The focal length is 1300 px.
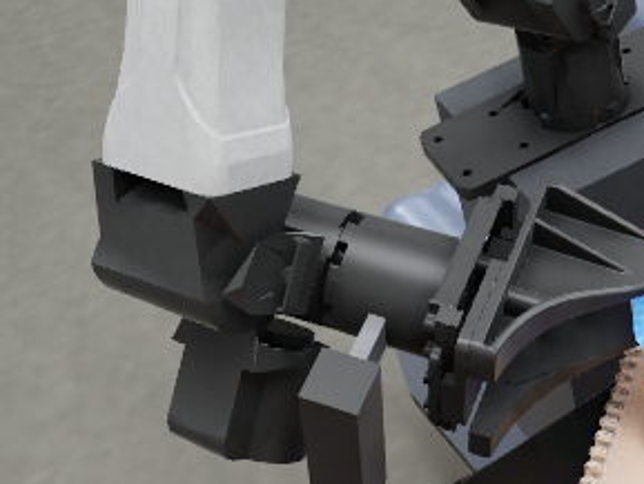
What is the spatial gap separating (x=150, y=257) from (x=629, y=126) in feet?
1.228

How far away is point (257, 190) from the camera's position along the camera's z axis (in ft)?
1.727

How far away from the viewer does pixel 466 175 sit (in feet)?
2.616

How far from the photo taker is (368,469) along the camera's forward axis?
548mm

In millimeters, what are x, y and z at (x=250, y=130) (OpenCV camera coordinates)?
(-28, -45, 519)

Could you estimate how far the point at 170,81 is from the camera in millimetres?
505

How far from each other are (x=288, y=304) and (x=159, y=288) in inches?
2.12

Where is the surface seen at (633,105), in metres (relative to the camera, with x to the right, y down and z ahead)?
(0.194, -0.085, 0.799)

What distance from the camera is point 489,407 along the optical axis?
22.86 inches

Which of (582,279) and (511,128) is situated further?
(511,128)

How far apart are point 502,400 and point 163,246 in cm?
16.9

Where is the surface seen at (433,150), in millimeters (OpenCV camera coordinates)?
(70, -58, 816)

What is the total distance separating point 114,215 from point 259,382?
4.13 inches

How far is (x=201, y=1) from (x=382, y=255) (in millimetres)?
149

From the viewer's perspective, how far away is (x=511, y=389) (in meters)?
0.585

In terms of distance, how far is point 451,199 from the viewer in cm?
131.0

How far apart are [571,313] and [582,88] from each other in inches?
10.06

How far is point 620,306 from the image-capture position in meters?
0.607

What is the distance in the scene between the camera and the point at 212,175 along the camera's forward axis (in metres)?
0.506
